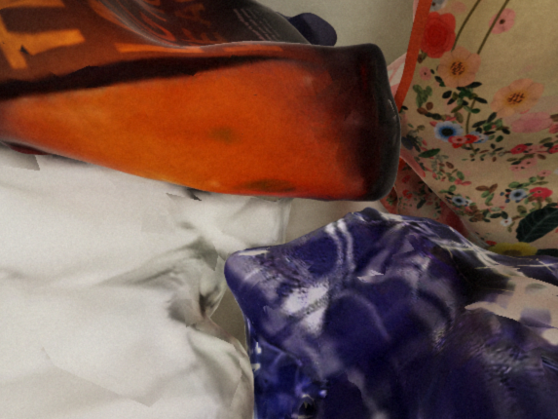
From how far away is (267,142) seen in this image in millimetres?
143

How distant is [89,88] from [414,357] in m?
0.19

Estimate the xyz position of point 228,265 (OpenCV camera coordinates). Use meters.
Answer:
(-0.031, 0.034, 0.162)

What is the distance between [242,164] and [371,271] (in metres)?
0.11

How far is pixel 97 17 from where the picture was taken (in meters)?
0.11

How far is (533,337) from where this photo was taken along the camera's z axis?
0.09 m

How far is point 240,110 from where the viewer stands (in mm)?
131

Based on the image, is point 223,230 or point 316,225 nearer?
point 223,230

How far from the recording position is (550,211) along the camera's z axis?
0.21 m

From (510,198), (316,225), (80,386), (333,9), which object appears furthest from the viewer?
(333,9)

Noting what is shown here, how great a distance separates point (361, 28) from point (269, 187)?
1.260 feet

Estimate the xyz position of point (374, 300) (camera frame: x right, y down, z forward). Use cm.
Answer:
(5.7, 5.5, 15.9)

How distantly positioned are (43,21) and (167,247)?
11.5 cm

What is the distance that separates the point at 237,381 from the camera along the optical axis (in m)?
0.11

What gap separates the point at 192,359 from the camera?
0.11 metres

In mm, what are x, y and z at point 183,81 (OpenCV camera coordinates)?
(-41, -55, 116)

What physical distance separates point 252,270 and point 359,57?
0.15 meters

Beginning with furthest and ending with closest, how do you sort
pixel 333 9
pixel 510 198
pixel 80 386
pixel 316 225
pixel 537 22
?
pixel 333 9, pixel 316 225, pixel 510 198, pixel 537 22, pixel 80 386

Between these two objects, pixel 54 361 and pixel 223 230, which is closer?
pixel 54 361

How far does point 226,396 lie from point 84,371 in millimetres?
55

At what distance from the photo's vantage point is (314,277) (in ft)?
0.56

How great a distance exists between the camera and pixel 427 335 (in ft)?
0.45

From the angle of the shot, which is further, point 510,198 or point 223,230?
point 510,198
